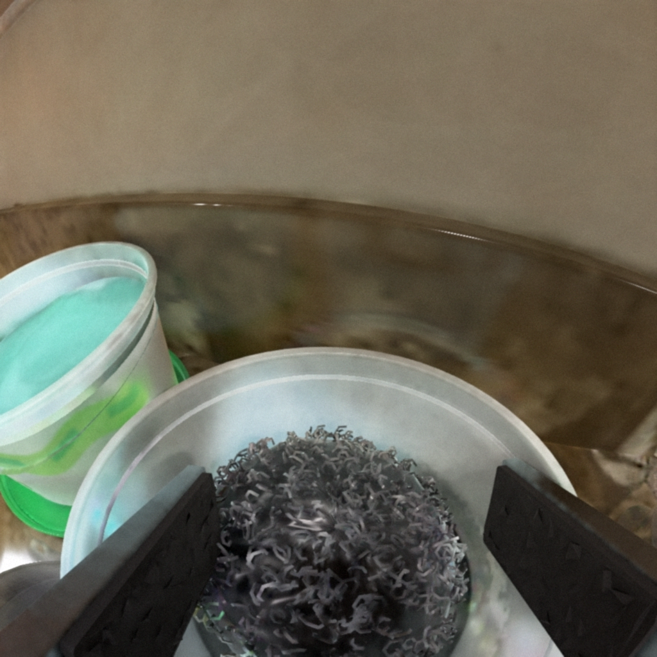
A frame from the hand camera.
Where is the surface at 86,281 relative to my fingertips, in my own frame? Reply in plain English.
Measured from the fingertips in the gripper frame, the surface at 86,281 lies 13.0 cm to the left, 6.5 cm up and 7.3 cm forward.
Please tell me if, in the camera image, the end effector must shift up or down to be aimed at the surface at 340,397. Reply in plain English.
To face the surface at 340,397 head-on, the arm should shift in its camera frame up.
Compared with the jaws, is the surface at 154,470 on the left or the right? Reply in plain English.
The lateral correction needed for the surface at 154,470 is to the left.
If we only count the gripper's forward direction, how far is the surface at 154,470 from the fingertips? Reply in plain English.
The remaining forward travel before the fingers are even with the surface at 154,470 is 1.1 cm.
